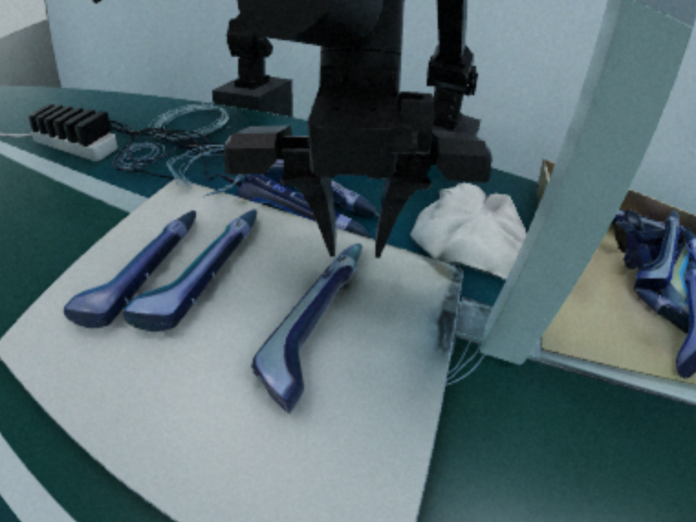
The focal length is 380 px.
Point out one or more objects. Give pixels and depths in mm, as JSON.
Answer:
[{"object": "crumpled white cloth", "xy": [489, 224], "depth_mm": 411}, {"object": "grey post", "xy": [599, 129], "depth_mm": 167}, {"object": "pen", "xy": [281, 381], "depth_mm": 256}, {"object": "power strip", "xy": [70, 134], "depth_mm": 535}]

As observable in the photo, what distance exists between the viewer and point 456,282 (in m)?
0.365

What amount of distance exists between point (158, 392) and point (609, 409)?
395 millimetres

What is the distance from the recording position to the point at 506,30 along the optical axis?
1.399m

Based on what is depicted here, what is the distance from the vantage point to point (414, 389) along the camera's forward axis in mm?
283

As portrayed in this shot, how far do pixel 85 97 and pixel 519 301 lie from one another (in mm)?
1124

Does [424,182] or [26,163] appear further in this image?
[26,163]

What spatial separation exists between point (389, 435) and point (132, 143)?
640 millimetres

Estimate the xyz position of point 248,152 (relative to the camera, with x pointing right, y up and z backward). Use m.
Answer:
(-0.068, 0.072, -0.245)

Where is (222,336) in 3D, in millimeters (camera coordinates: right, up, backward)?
(-108, -64, -311)

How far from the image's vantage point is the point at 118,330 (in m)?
0.306

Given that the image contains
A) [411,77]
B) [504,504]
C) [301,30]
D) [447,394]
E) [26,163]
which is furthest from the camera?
[411,77]

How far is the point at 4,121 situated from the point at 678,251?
1.593m

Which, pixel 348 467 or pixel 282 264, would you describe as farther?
pixel 282 264

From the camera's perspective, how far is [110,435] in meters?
0.237

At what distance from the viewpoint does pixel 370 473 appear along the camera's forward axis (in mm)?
235

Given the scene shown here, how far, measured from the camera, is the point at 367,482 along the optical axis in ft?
0.755

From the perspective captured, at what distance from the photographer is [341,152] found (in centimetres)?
19.3
